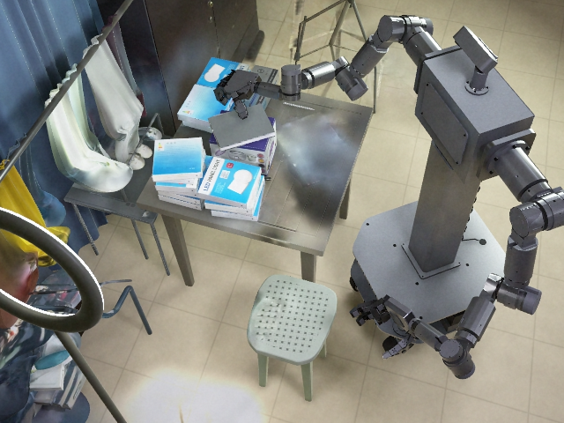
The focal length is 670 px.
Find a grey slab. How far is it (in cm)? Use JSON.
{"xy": [233, 133], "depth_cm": 243.9}
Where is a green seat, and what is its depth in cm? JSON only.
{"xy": [302, 323], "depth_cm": 242.0}
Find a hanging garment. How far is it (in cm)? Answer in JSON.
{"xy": [105, 77], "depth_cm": 247.0}
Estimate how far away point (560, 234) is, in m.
3.173
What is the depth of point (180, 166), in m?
2.344
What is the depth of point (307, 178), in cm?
254.0
